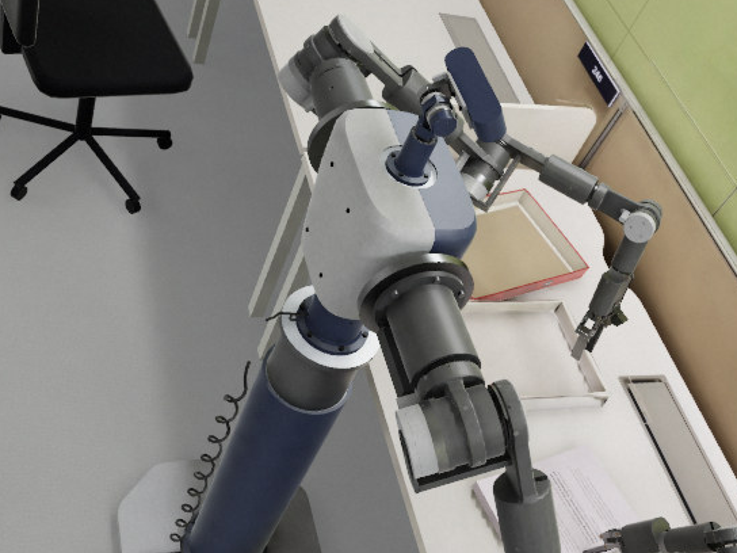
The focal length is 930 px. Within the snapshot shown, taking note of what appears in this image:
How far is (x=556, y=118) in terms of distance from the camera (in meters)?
2.44

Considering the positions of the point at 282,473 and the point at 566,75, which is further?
the point at 566,75

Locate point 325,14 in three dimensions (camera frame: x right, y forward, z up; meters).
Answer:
(-0.125, 2.717, 0.765)

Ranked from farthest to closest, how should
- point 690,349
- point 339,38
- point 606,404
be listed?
1. point 690,349
2. point 606,404
3. point 339,38

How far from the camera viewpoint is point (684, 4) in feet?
7.55

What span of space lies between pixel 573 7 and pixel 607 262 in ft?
2.55

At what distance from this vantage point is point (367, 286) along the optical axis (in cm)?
131.9

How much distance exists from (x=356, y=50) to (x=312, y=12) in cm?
113.5

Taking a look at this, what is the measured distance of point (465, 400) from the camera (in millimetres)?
1203

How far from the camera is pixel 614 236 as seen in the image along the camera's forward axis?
247.3 cm

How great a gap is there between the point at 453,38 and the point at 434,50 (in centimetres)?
11.8

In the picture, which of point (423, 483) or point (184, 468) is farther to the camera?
point (184, 468)

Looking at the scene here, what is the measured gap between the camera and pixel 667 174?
2295mm

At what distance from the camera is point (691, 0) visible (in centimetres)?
228.2

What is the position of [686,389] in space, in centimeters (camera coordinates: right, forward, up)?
(74.2, 217.2, -26.4)

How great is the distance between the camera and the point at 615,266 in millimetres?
1855

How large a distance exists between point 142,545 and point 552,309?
3.700 ft
